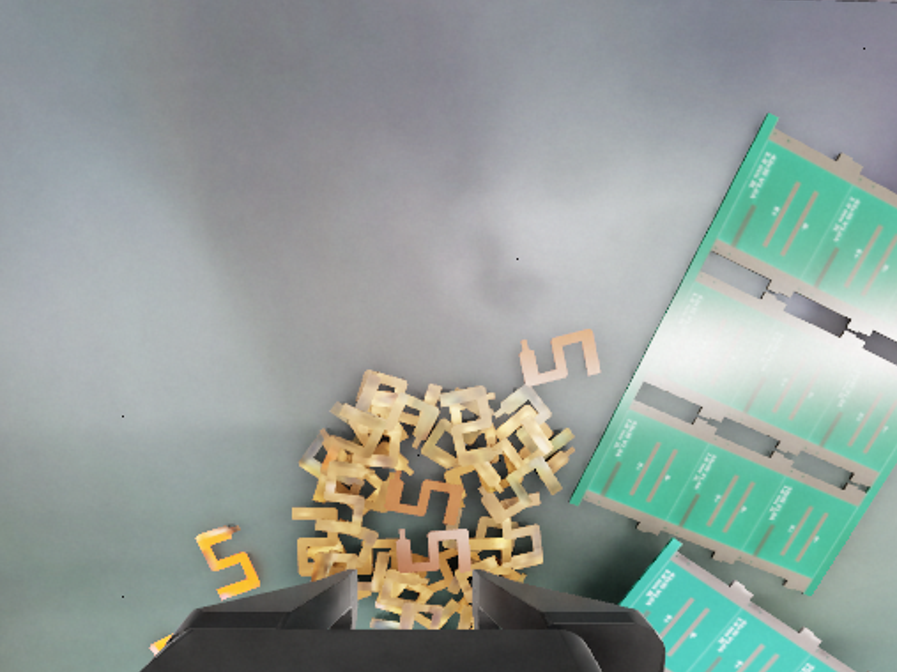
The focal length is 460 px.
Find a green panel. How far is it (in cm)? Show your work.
Location: (874, 412)
Endpoints: (707, 548), (889, 190)
Span in the image = √((889 - 707)² + (548 - 190)²) = 402 px
True span ≈ 14.3 cm
Depth = focal length × true span / span in the image = 460 × 14.3 / 402 = 16.4 cm
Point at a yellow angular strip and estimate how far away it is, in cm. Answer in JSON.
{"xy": [354, 524], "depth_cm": 17.2}
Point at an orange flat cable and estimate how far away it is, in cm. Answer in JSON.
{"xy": [404, 547], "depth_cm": 17.7}
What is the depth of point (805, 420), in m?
0.178
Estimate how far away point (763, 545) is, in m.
0.188
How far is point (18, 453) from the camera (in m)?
0.167
